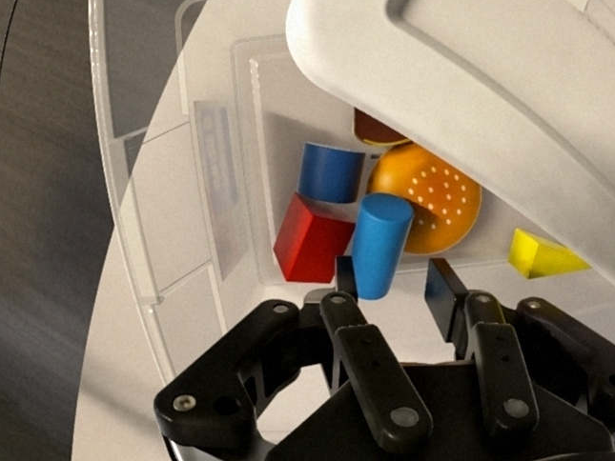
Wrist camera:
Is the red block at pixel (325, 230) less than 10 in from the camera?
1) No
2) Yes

2) Yes

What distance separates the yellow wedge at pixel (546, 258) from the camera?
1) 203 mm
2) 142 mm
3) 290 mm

1) 203 mm

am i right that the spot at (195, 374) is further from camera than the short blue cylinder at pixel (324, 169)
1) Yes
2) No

2) No

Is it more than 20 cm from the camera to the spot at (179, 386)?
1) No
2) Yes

1) No

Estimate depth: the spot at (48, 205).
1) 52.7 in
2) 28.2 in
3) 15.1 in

1) 52.7 in

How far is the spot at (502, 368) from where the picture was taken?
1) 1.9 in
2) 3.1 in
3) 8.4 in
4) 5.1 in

2) 3.1 in

